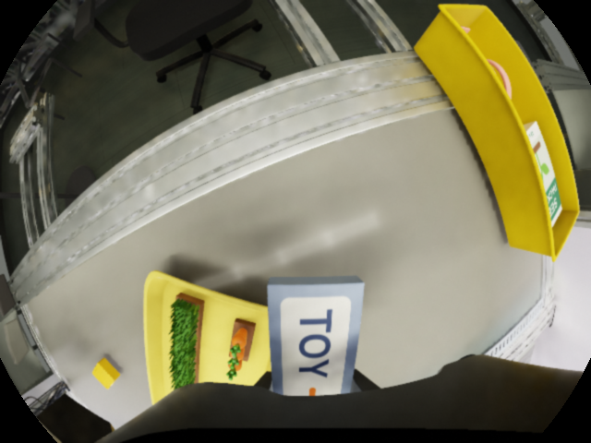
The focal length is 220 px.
Pick the nearer of the orange-yellow block near x=100, y=369 and the toy carrots near x=238, y=347.

toy carrots

What's the length of the vector from the toy turf near x=186, y=309 to the yellow bin near x=462, y=65? [centimetres] Just the number.

38.2

Is the toy packet near x=305, y=327 more in the foreground than the point at x=373, y=65? (yes/no)

yes

Which is closer to the camera if you compare the point at x=156, y=176 and the toy turf near x=186, y=309?

toy turf near x=186, y=309

which is nearer, the point at x=82, y=101 or the yellow bin near x=462, y=65

yellow bin near x=462, y=65

